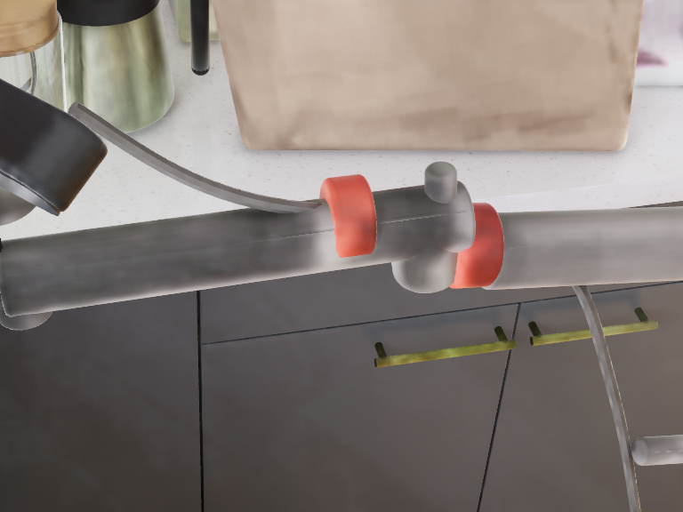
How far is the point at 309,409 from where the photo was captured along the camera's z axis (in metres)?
1.575

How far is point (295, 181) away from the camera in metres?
1.380

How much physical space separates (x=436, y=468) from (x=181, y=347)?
453 mm

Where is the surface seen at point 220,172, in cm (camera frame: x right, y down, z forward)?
(-13.4, -9.3, 138.5)

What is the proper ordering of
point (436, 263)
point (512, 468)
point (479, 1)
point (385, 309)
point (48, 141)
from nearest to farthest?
point (48, 141), point (436, 263), point (479, 1), point (385, 309), point (512, 468)

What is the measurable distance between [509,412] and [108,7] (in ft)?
2.483

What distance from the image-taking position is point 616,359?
1.664 m

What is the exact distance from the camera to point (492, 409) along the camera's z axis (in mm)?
1665

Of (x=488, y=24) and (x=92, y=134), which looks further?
(x=488, y=24)

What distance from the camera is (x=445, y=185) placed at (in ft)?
1.965

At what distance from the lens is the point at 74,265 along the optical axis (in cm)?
56.8

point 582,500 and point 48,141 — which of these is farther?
point 582,500

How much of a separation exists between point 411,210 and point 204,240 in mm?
101

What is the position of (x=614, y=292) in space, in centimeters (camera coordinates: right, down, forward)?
(34.5, 4.5, 157.7)

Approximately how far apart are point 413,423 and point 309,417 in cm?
15.0

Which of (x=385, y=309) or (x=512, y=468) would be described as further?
(x=512, y=468)

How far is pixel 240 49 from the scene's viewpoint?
132.8cm

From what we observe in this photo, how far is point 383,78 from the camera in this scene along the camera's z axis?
1.367 metres

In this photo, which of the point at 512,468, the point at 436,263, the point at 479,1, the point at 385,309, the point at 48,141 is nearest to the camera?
the point at 48,141

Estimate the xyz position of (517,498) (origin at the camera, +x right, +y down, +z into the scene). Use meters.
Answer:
(0.254, 0.351, 1.809)

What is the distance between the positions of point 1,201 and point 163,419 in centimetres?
102.0

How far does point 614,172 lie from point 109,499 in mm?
748

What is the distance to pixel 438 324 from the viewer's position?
153.4cm
